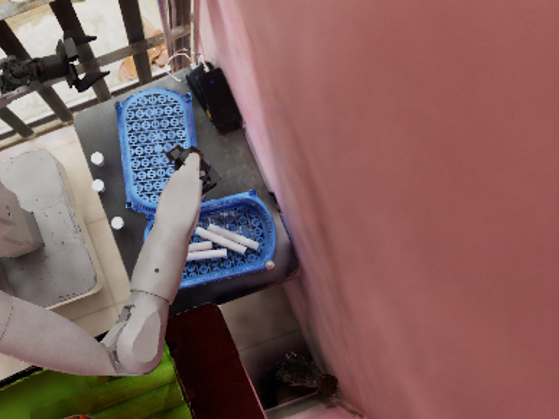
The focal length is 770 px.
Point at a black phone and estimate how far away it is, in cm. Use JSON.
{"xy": [218, 88], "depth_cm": 203.9}
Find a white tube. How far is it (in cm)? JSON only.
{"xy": [241, 247], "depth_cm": 199.4}
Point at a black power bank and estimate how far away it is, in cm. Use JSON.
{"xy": [198, 70], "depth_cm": 205.0}
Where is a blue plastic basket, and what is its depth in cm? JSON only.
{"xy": [266, 252], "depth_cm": 200.7}
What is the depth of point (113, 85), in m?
2.849
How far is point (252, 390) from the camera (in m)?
2.004
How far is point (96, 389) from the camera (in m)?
1.878
